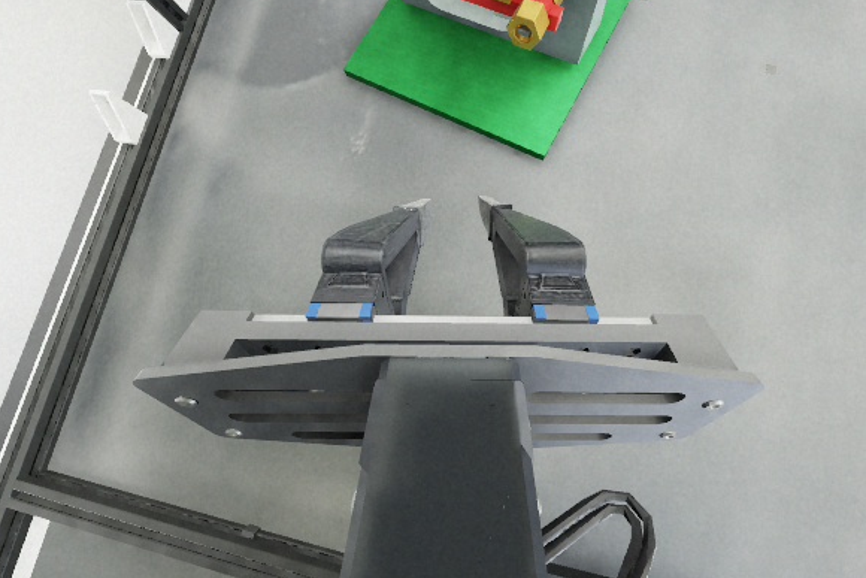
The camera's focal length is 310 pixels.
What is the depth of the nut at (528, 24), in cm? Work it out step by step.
Real span ≈ 2.2 cm
Edge pixels: (512, 16), (544, 32)
Span in pixels = √((544 − 512)² + (32 − 16)²) = 36 px
Distance = focal length × real span ÷ span in pixels = 310 × 2.2 ÷ 36 = 18.9 cm
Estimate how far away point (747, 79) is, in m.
0.253
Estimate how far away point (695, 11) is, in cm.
26.9
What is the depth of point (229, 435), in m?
0.097
